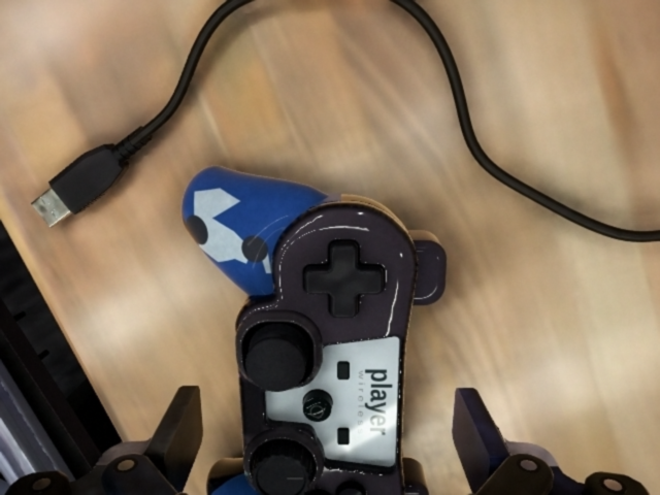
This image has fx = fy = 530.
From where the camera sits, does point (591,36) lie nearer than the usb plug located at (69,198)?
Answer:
Yes.
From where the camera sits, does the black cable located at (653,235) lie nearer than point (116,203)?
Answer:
Yes.
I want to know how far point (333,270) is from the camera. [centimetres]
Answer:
16.1 centimetres.
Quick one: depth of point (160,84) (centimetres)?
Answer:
19.7 centimetres.
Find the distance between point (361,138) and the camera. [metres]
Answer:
0.195 metres.
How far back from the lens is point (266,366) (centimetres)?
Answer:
16.0 centimetres.
